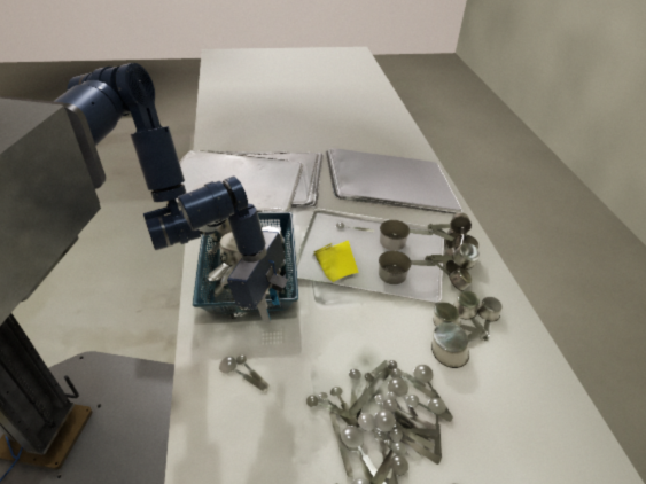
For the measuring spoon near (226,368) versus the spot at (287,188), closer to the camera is the measuring spoon near (226,368).
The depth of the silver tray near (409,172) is 164 cm.
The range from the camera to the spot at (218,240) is 128 cm.
